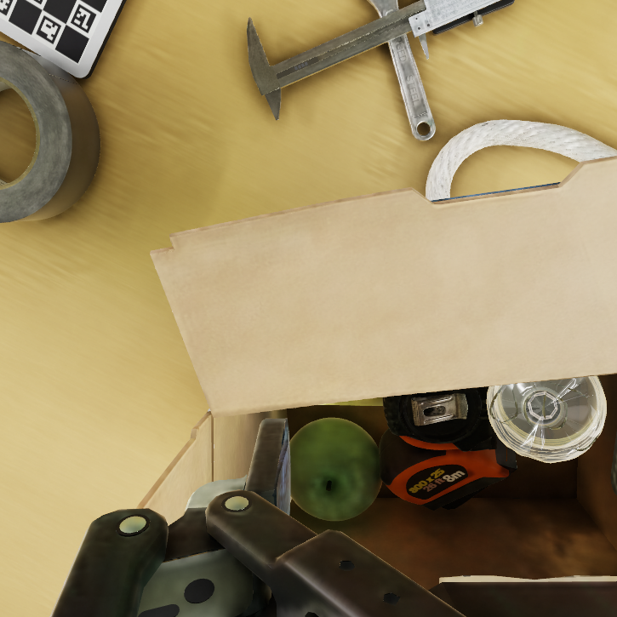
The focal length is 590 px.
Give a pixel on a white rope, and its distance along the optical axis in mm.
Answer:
[568, 147], 415 mm

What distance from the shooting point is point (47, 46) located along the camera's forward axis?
1.455ft

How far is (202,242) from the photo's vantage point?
0.636 ft

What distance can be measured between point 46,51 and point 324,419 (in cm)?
34.5

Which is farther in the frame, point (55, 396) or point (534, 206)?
point (55, 396)

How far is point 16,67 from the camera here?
1.343 feet

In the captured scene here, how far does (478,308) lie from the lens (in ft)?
0.698

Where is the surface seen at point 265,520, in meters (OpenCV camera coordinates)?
(-0.008, 0.038, 0.105)

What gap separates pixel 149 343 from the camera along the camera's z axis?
1.596ft

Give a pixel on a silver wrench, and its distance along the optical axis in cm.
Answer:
(412,84), 42.6 cm

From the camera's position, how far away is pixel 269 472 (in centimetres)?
12.6

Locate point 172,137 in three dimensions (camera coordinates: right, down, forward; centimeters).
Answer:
(-10.4, -13.1, 45.4)

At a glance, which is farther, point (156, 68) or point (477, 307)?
point (156, 68)

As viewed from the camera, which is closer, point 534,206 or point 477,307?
point 534,206

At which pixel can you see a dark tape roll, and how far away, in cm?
(50,99), 41.1 cm

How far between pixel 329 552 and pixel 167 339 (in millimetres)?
412

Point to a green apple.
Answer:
(334, 471)

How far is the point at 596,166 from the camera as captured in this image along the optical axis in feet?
0.599

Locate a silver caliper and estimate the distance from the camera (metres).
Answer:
(437, 12), 0.410 metres

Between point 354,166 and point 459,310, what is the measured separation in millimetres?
257

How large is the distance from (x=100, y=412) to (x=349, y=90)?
1.079 feet

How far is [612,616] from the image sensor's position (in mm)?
86
